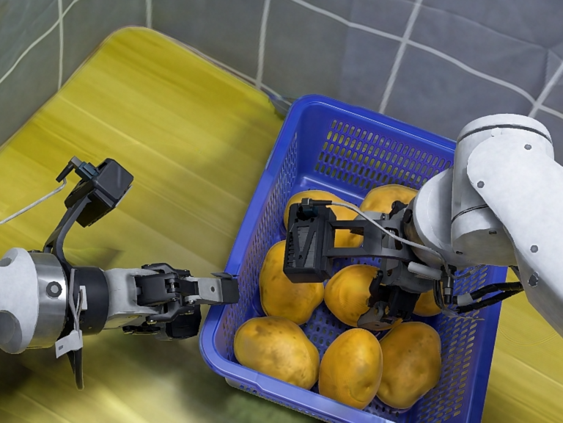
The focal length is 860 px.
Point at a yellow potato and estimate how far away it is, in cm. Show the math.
Pixel: (363, 366)
Opposite edges: (324, 355), (381, 376)
Span in pixels = √((381 - 324)² + (376 - 355)²) = 61 px
True span ≈ 5.7 cm
Depth = focal length × true span / span in pixels = 860 × 5.7 / 61 = 80.4 cm
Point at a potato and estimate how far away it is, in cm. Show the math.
Pixel: (416, 347)
Opposite edges: (407, 408), (411, 321)
Span in pixels = √((411 - 407)² + (408 - 321)²) = 87 px
True span ≈ 8.7 cm
Depth = focal length × true span / span in pixels = 860 × 8.7 / 87 = 86.0 cm
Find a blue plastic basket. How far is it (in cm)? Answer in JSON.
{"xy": [313, 122], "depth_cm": 94.8}
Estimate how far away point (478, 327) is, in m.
0.835
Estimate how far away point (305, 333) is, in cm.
90.1
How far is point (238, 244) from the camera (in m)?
0.818
